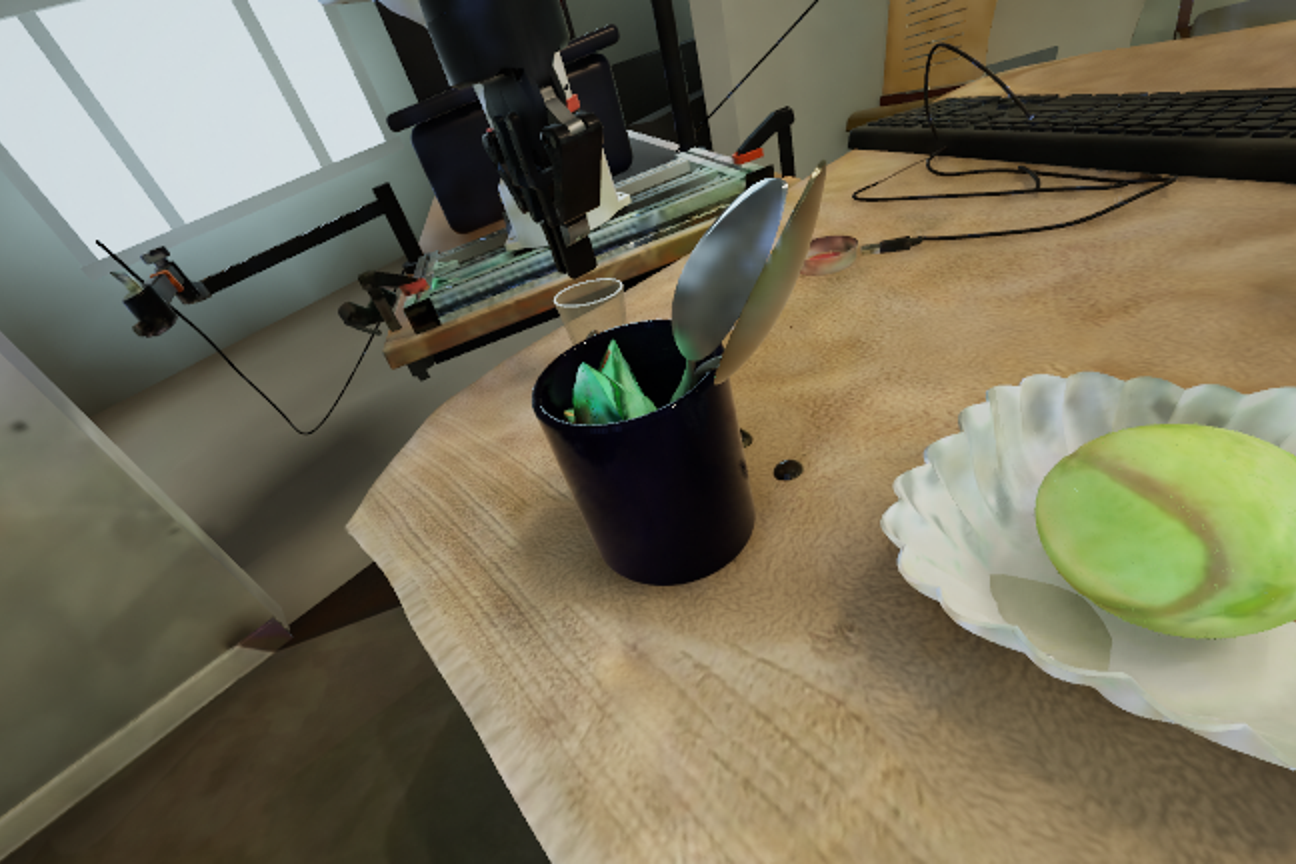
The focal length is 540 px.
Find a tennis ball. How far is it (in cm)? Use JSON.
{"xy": [1219, 567], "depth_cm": 14.0}
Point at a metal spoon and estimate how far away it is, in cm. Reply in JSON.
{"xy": [727, 289], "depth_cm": 12.8}
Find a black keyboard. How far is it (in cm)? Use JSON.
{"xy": [1115, 127], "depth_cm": 41.7}
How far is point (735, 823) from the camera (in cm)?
17.0
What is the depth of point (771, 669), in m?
0.20
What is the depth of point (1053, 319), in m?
0.31
